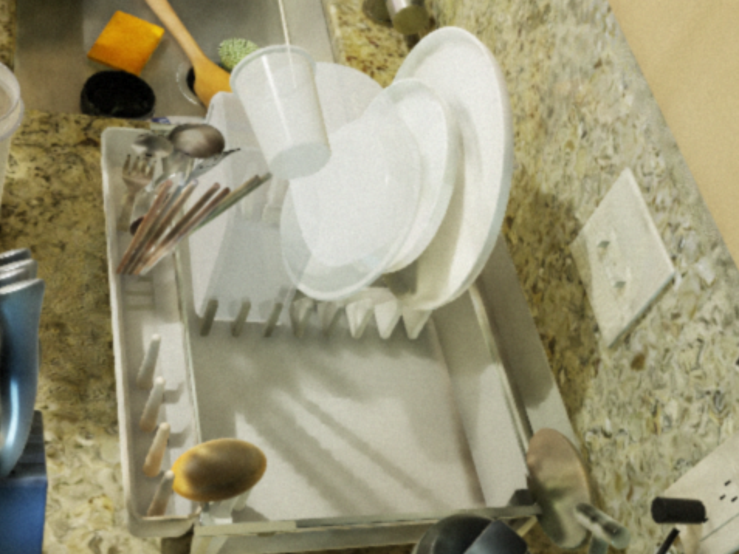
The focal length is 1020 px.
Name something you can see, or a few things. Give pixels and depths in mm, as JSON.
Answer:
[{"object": "frosted cup", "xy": [278, 99], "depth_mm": 845}, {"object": "orange sponge", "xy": [115, 51], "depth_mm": 1388}]

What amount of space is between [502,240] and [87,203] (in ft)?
1.38

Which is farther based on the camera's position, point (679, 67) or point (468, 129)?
point (468, 129)

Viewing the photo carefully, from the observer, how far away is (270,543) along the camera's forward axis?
2.655ft

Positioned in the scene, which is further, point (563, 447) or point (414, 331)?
point (414, 331)

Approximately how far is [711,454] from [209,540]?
0.38m

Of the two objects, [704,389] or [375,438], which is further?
[375,438]

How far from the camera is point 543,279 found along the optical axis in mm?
1042

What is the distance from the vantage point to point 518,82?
111.6cm

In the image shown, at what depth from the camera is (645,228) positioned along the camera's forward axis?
0.87m

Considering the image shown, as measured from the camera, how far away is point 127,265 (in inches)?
34.95

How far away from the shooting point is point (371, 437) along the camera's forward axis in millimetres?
936

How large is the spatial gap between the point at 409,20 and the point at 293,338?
20.12 inches

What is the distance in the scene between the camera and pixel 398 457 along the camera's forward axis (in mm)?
931

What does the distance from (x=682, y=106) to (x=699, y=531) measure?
50.3 cm

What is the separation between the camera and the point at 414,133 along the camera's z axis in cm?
97.3

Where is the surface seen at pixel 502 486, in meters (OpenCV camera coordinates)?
(0.119, 0.187, 0.909)

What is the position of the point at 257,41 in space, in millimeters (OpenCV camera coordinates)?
(-166, -352, 1527)
